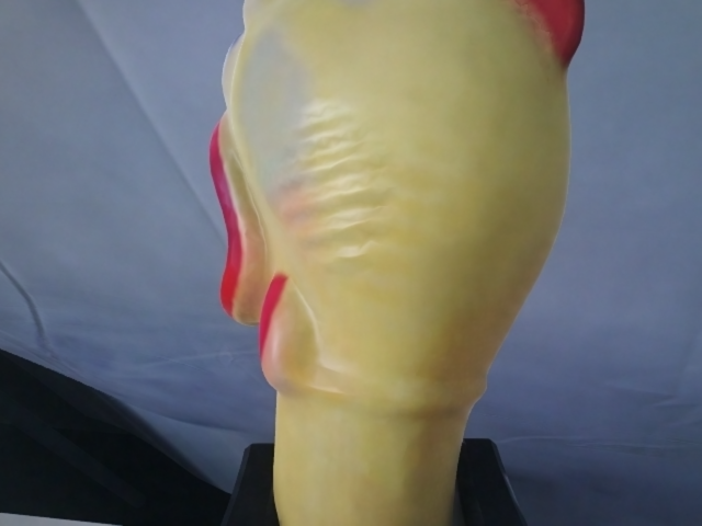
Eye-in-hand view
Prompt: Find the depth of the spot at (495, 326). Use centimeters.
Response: 10

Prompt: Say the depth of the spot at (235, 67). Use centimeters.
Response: 10

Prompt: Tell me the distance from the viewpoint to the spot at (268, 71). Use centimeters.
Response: 10

